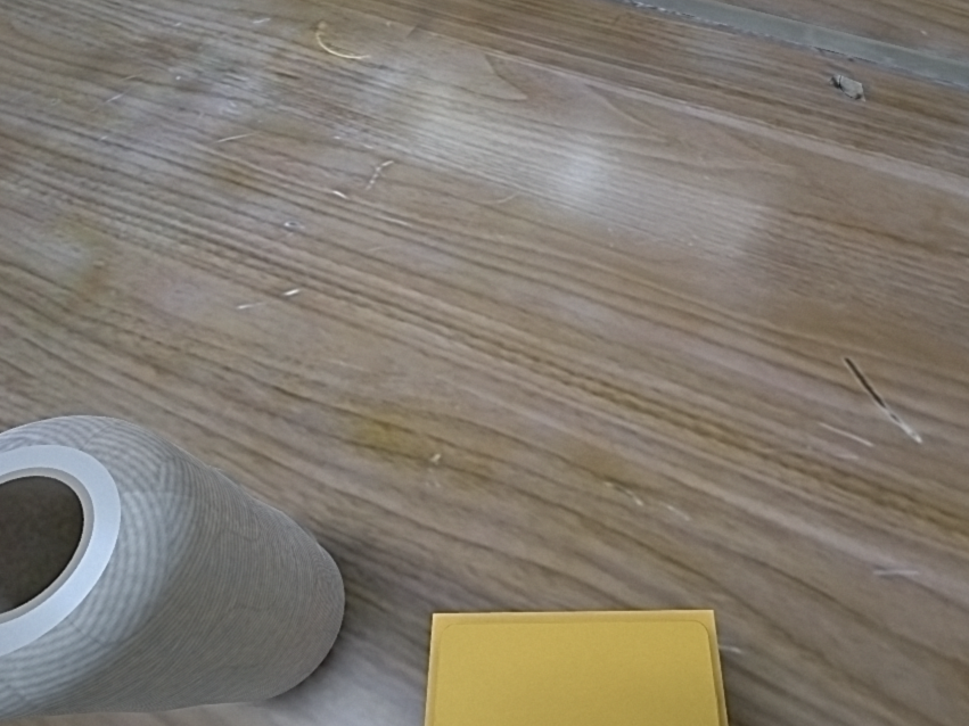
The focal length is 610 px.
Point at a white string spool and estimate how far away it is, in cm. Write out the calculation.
Pixel: (208, 578)
Opposite edges: (88, 415), (106, 712)
Apparent size = √((106 - 88)² + (712 - 415)²) = 298 px
Real size ≈ 5.1 cm
Depth = focal length × real size / apparent size = 610 × 5.1 / 298 = 10.4 cm
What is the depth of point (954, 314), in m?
0.235
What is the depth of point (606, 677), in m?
0.128
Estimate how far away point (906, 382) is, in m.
0.221
